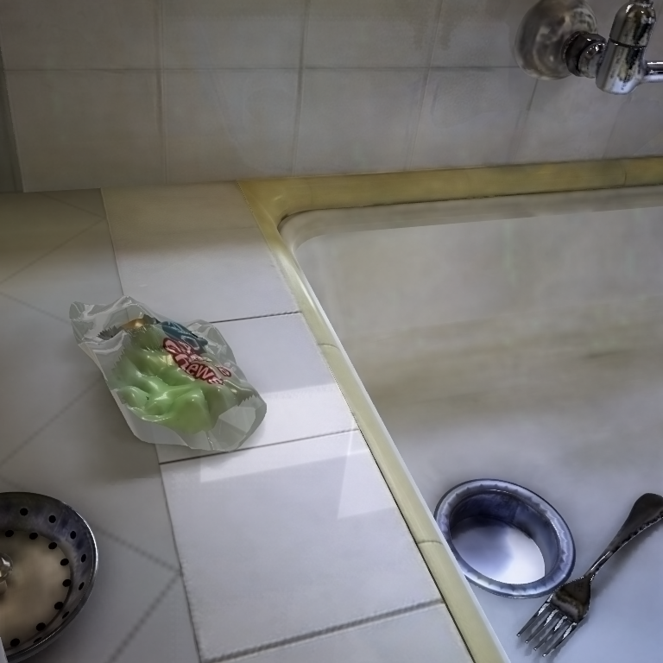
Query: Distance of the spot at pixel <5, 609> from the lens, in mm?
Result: approximately 297 mm
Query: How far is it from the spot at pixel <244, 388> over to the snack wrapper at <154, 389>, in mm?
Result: approximately 47 mm
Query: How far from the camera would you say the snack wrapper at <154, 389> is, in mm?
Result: approximately 386 mm
